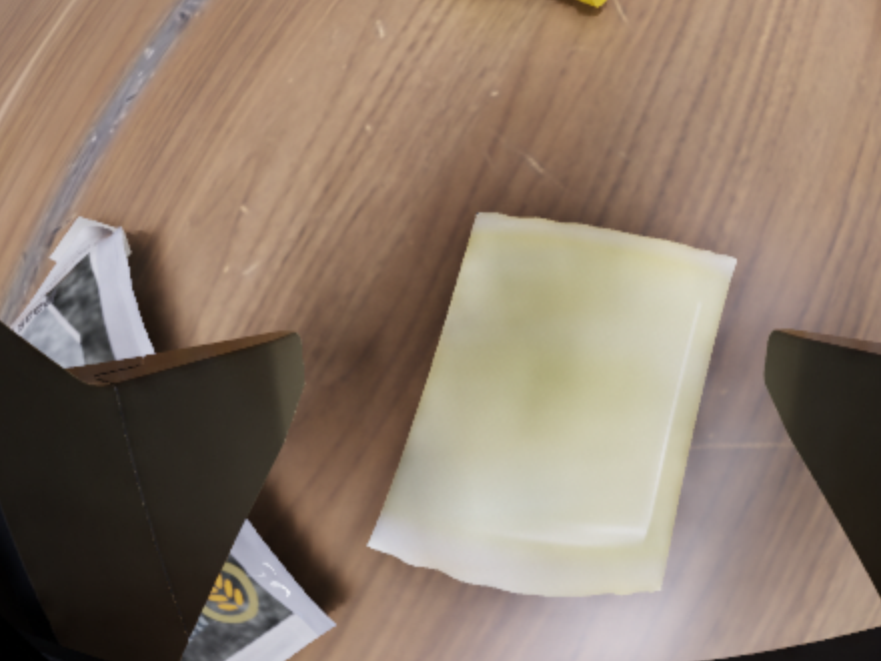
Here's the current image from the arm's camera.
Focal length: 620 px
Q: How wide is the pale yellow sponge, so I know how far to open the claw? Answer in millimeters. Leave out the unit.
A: 70
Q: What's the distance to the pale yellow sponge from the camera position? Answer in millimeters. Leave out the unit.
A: 158
